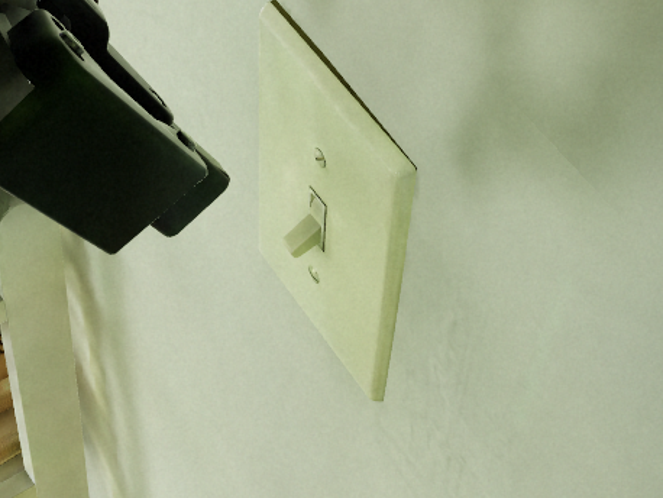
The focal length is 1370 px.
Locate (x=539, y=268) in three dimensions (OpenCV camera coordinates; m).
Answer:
(0.051, 0.005, 0.339)

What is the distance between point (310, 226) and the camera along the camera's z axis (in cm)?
44.3

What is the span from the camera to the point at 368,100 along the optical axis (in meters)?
0.388

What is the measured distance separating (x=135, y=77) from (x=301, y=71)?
0.115 m

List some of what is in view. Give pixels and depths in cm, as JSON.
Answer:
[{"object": "light switch toggle", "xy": [310, 238], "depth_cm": 44.3}]

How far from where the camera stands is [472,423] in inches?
16.25

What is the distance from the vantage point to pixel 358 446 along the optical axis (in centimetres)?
51.6

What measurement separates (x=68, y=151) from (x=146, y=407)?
0.616 metres

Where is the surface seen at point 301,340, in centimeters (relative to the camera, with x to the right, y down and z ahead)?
(-1.1, 3.5, 52.6)

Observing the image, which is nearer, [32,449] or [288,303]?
[288,303]

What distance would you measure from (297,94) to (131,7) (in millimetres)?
167

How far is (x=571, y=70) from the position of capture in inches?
11.53

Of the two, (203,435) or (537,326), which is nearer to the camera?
(537,326)

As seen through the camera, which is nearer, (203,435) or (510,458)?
(510,458)

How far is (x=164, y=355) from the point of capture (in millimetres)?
751

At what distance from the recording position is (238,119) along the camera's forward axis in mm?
492

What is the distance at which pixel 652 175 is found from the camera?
11.12 inches

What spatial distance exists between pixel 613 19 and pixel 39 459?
2.638ft
